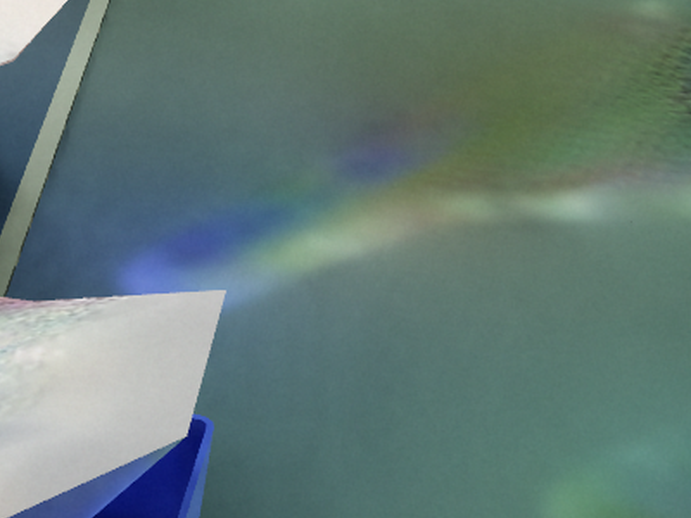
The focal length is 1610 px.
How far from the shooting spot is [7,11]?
0.630 meters

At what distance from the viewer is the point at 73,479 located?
446 mm

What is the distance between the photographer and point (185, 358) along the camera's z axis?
499 millimetres

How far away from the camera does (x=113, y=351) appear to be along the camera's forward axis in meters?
0.498

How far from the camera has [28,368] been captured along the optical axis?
19.25 inches

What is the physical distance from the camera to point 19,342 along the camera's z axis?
0.502 meters

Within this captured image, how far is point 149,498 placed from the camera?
57.1 centimetres

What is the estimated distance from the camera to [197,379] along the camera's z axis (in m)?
0.490
